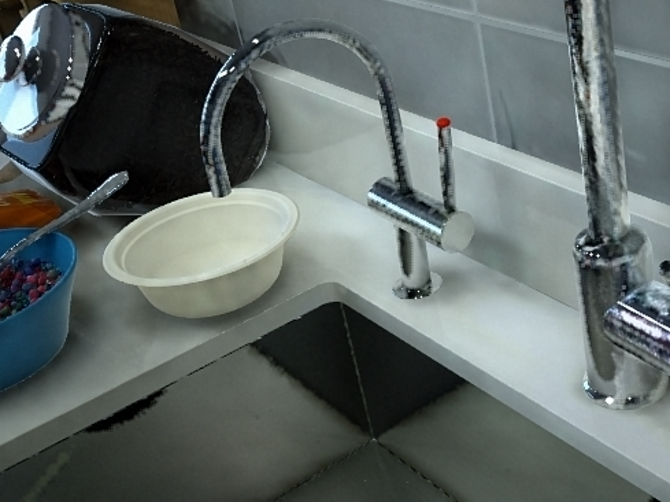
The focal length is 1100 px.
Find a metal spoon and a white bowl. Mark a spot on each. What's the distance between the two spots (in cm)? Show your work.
Metal spoon: at (100, 195), depth ≈ 90.8 cm
White bowl: at (234, 240), depth ≈ 93.8 cm
Gap across the image ≈ 11.1 cm
Depth gap = 93.8 - 90.8 = 3.0 cm
Distance = √(gap across the image² + depth gap²) = √(11.1² + 3.0²) = 11.5 cm
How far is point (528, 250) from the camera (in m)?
0.81
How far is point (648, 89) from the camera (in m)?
0.68
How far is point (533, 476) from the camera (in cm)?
76.5
